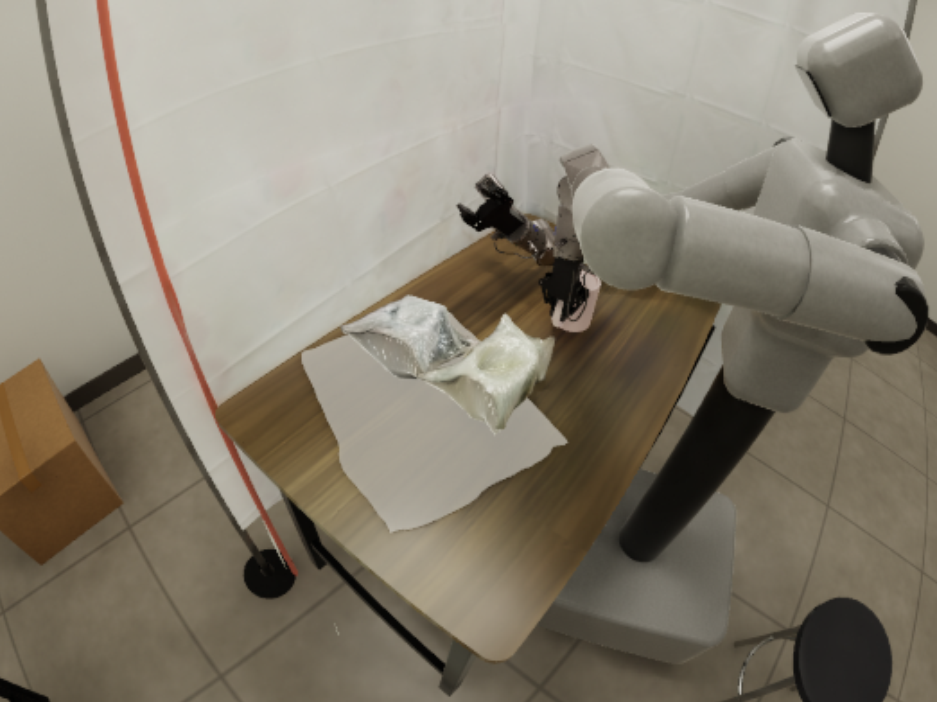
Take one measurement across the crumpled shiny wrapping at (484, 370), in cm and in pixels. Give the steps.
Real size ~ 15.7 cm
Endpoints: (457, 404), (519, 328)
Apparent size = sqrt((519 - 457)**2 + (404 - 328)**2) = 98 px
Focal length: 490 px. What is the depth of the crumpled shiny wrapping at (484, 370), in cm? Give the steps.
Depth = focal length * real size / apparent size = 490 * 15.7 / 98 = 78.5 cm
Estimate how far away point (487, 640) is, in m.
0.512
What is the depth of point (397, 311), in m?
0.804
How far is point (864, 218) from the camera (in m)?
0.386
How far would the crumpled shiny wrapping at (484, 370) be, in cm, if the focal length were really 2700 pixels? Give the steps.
Depth = focal length * real size / apparent size = 2700 * 15.7 / 98 = 432.6 cm
